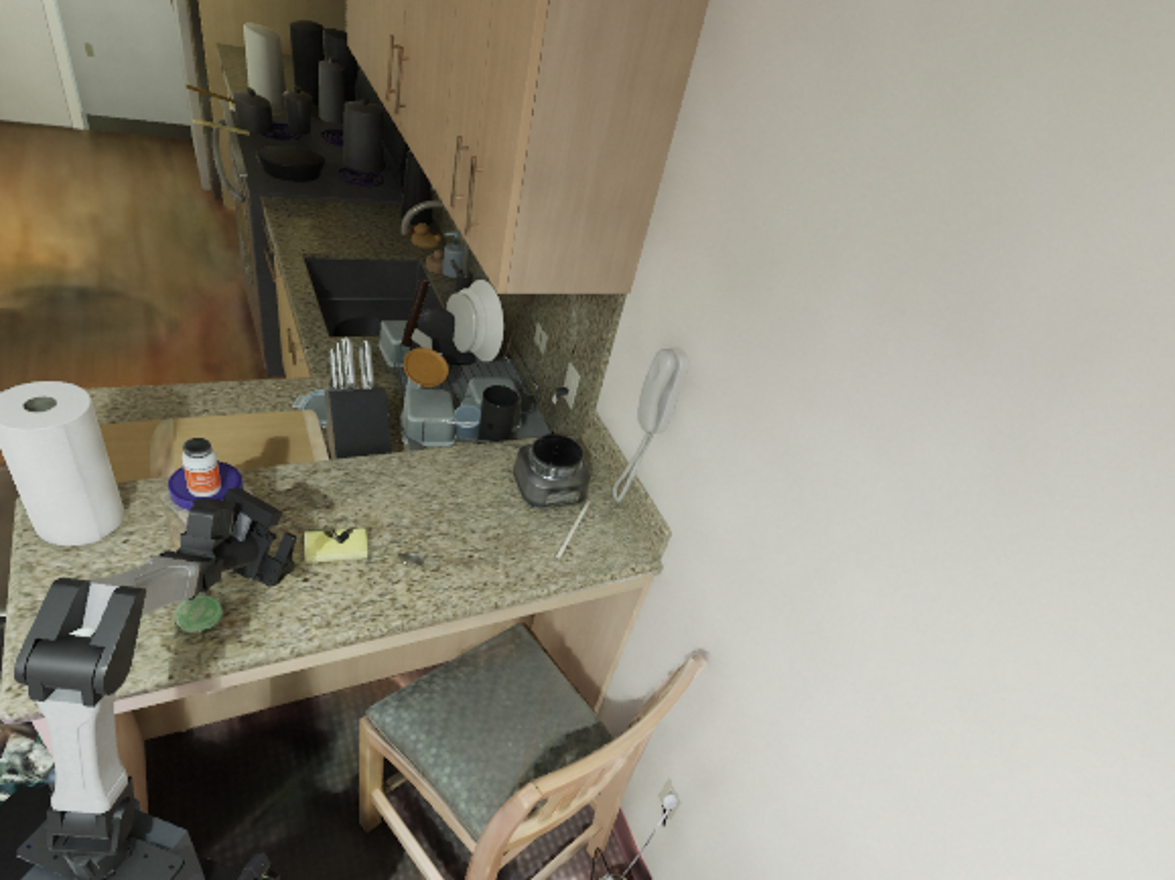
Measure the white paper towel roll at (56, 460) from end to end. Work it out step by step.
Physical size ≈ 30.5 cm
Edges: (31, 383), (84, 543)
Size in the image = sqrt((84 - 31)^2 + (543 - 383)^2) = 169 px
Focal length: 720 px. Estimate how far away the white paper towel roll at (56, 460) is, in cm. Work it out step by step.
Distance = focal length * physical size / size in the image = 720 * 30.5 / 169 = 129.9 cm
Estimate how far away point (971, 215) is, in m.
0.938
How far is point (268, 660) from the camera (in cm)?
130.5
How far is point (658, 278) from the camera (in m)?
1.592
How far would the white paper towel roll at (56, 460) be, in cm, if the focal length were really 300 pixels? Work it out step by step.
Distance = focal length * physical size / size in the image = 300 * 30.5 / 169 = 54.1 cm
